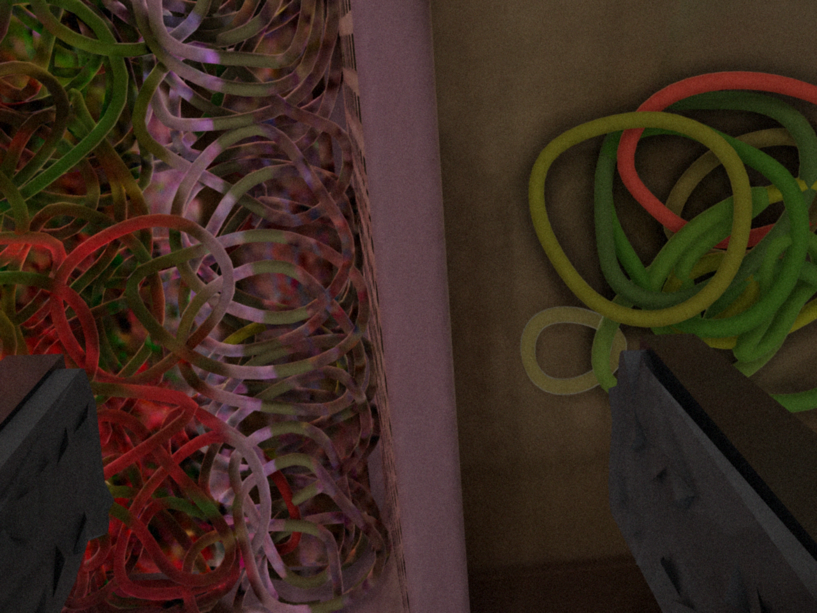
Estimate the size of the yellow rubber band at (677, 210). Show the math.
True size ~ 3.3 cm
Edges: (541, 245), (751, 192)
Apparent size = sqrt((751 - 541)**2 + (245 - 192)**2) = 217 px
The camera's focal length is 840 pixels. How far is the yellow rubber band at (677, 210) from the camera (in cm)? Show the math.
Depth = focal length * true size / apparent size = 840 * 3.3 / 217 = 12.8 cm
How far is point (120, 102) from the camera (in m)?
0.124
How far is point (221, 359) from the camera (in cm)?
15.2
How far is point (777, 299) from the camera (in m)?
0.139
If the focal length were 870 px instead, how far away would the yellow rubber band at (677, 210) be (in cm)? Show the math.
Depth = focal length * true size / apparent size = 870 * 3.3 / 217 = 13.2 cm
